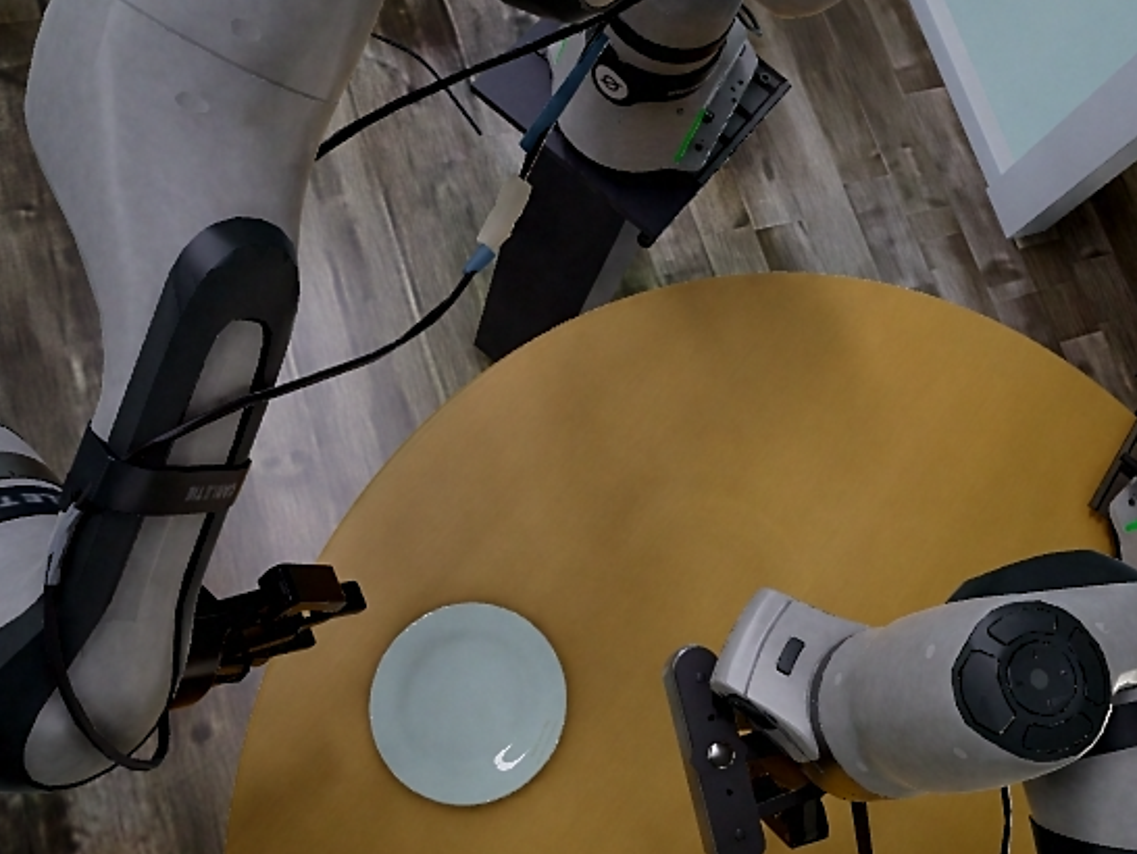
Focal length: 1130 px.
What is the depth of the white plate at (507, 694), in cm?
86.1
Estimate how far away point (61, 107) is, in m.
0.421
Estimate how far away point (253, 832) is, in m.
0.851
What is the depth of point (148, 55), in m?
0.411
